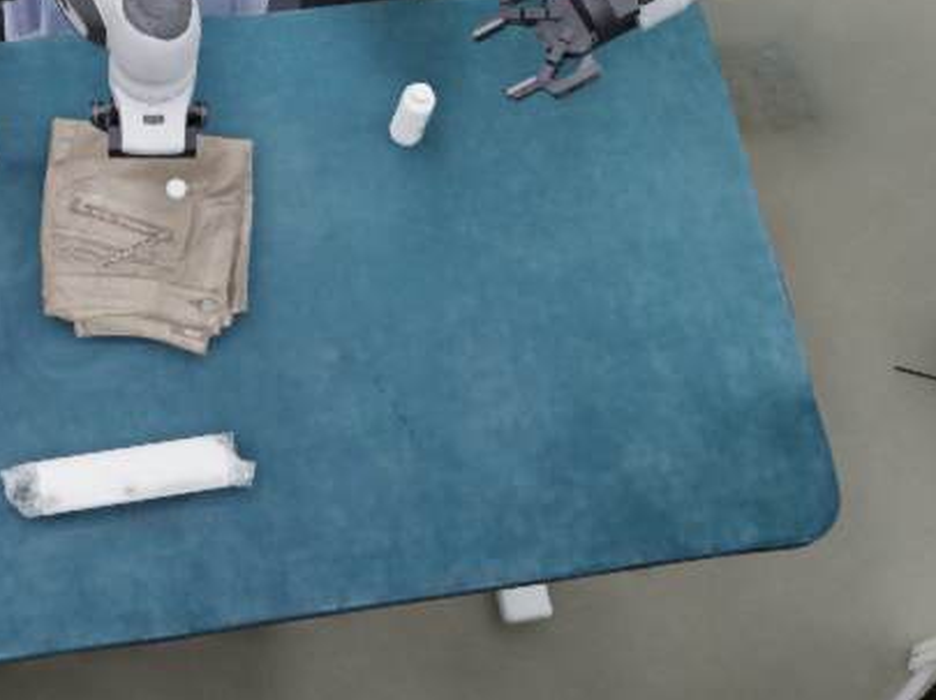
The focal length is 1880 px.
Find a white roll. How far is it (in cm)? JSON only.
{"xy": [28, 481], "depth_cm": 194.7}
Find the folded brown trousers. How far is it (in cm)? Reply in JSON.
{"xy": [165, 285], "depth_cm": 206.1}
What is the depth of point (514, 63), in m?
2.240
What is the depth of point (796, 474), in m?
2.043
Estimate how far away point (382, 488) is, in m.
2.005
